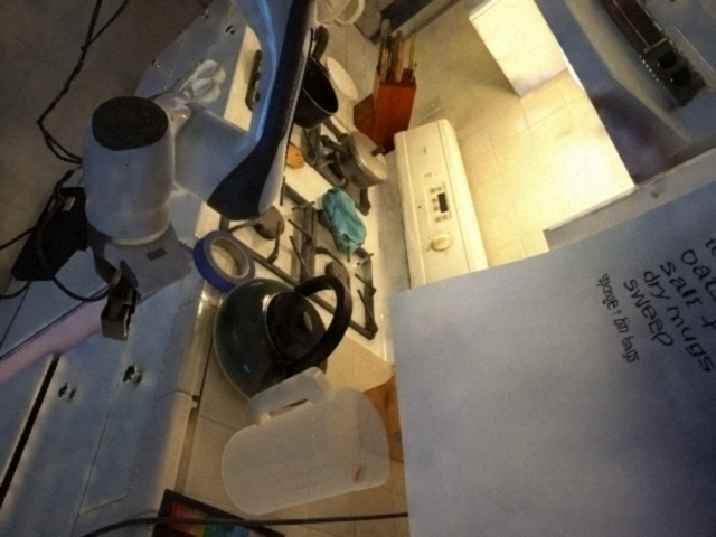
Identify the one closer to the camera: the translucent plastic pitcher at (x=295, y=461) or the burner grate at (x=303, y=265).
the translucent plastic pitcher
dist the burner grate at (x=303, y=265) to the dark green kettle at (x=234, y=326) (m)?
0.326 meters
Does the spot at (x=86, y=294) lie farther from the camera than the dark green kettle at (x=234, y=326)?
yes
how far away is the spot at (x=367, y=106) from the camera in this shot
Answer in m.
1.663 meters
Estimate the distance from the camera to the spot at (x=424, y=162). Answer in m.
1.494 meters
